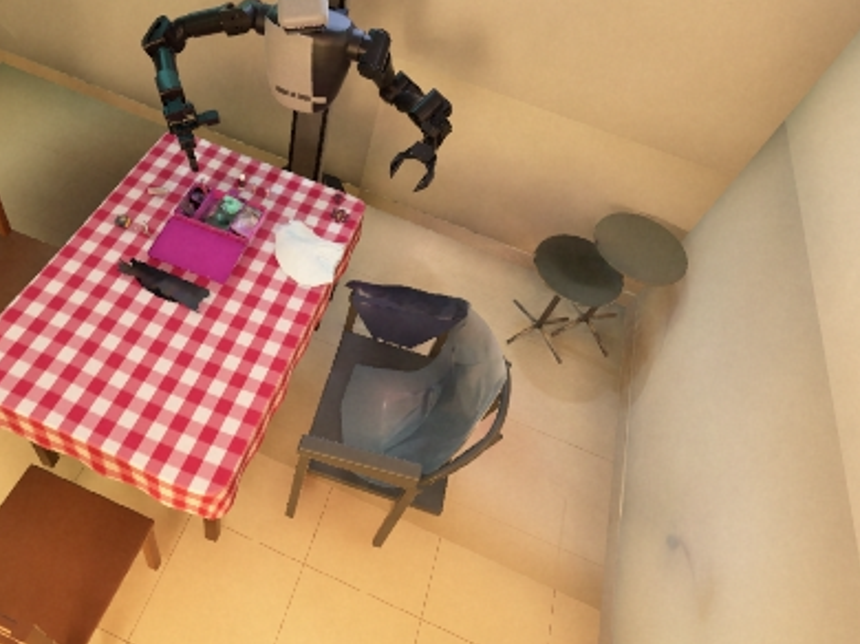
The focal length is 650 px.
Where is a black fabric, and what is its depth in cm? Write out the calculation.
Location: (184, 292)
Endpoints: (119, 266), (202, 300)
Apparent size = sqrt((202 - 119)^2 + (300 - 266)^2) = 90 px
Actual size: about 30.1 cm
Distance from the camera = focal length * actual size / apparent size = 650 * 30.1 / 90 = 217.4 cm
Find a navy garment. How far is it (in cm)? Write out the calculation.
Location: (398, 323)
Endpoints: (353, 305), (451, 326)
Apparent size = sqrt((451 - 353)^2 + (326 - 305)^2) = 100 px
Actual size: about 35.4 cm
Distance from the camera = focal length * actual size / apparent size = 650 * 35.4 / 100 = 230.1 cm
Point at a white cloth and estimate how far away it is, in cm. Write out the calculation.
Location: (309, 250)
Endpoints: (275, 239), (335, 269)
Apparent size = sqrt((335 - 275)^2 + (269 - 239)^2) = 67 px
Actual size: about 23.4 cm
Distance from the camera = focal length * actual size / apparent size = 650 * 23.4 / 67 = 227.0 cm
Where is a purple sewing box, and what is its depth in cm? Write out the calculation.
Location: (215, 248)
Endpoints: (174, 211), (242, 252)
Apparent size = sqrt((242 - 174)^2 + (252 - 211)^2) = 79 px
Actual size: about 28.1 cm
Distance from the camera = focal length * actual size / apparent size = 650 * 28.1 / 79 = 231.2 cm
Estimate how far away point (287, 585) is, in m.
2.281
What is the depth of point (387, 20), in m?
2.731
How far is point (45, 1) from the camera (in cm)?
339.6
